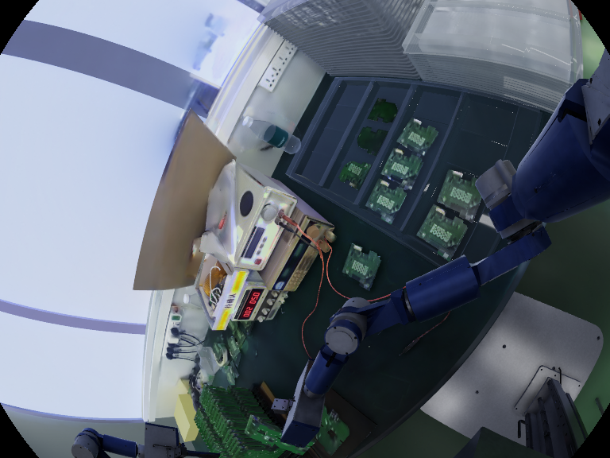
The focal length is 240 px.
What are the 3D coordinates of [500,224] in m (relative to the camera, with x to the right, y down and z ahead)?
(0.239, -0.005, 0.228)

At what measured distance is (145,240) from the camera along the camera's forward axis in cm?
61.9

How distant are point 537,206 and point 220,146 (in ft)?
2.27

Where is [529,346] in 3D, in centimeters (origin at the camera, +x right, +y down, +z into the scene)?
(68.1, 35.6, 44.4)

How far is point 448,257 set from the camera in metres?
0.38

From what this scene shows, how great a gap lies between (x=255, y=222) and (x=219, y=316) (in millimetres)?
273

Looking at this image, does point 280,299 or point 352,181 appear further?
point 280,299

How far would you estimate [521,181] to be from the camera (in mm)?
140

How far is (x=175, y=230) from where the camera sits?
660 mm

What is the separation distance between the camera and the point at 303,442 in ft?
0.94

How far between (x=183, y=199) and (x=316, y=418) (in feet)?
2.07

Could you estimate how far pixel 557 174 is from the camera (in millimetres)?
85

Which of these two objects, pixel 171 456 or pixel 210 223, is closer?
pixel 171 456

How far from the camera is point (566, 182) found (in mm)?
79

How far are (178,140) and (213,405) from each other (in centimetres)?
75.8

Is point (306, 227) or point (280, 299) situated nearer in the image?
point (306, 227)

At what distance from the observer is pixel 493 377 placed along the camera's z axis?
49.8 centimetres
